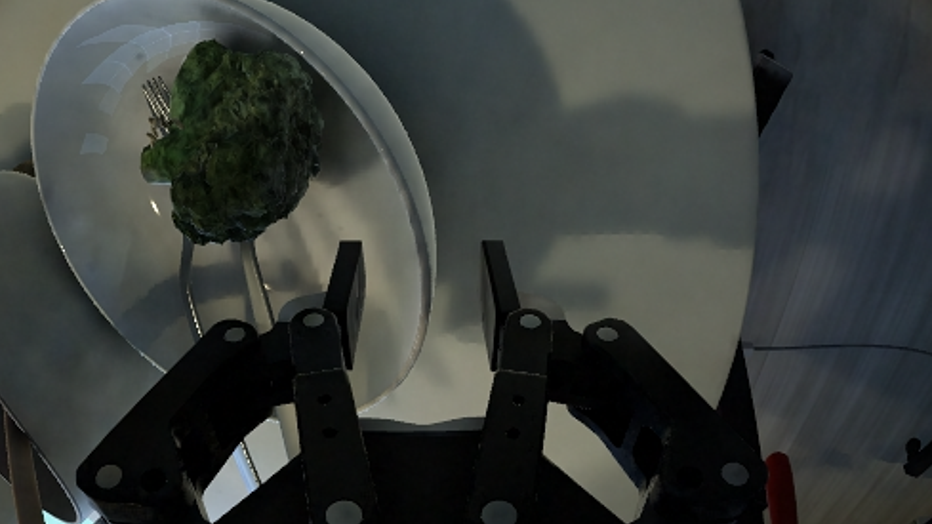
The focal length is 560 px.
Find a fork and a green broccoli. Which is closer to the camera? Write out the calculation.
Fork: pixel (187, 302), depth ~ 21.0 cm
Green broccoli: pixel (246, 138), depth ~ 15.6 cm
Comparison: 15.6 < 21.0
Answer: green broccoli
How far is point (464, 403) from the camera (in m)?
0.255
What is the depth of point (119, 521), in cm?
8.5
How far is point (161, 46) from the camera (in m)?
0.195
